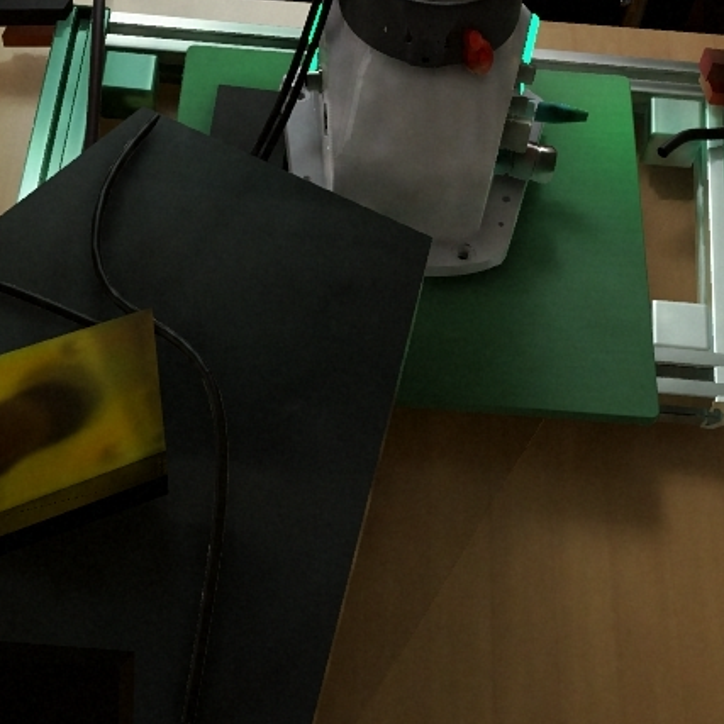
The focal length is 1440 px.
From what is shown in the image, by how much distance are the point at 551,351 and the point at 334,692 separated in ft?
0.858

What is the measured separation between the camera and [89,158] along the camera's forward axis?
2.755 ft

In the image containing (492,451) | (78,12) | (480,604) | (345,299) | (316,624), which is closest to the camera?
(316,624)

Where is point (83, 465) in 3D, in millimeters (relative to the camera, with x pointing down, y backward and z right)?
(49, -673, -131)

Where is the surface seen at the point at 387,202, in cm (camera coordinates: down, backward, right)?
(-10.1, -92.1, 1.6)

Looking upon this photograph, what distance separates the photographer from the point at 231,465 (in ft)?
2.391

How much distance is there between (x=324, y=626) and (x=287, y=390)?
0.136m

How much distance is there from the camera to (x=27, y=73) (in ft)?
3.578

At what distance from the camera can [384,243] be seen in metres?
0.825

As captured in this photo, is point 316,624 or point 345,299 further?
point 345,299

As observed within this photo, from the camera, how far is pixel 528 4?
193.3cm

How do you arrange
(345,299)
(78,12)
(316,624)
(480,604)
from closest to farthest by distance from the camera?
(316,624), (345,299), (480,604), (78,12)

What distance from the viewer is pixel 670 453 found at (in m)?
0.944

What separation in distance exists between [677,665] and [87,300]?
40.8cm

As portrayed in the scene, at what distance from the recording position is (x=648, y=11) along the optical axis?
1.751m

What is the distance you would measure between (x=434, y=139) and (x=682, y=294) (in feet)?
0.760

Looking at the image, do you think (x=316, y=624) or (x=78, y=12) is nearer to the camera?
(x=316, y=624)

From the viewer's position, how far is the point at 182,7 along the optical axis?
1.145m

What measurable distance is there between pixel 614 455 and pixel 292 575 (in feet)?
1.035

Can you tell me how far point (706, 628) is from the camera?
874 mm

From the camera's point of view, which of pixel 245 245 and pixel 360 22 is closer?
pixel 245 245

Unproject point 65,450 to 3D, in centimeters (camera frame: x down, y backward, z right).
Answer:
(4.2, -67.7, -14.0)

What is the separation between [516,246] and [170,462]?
345 mm
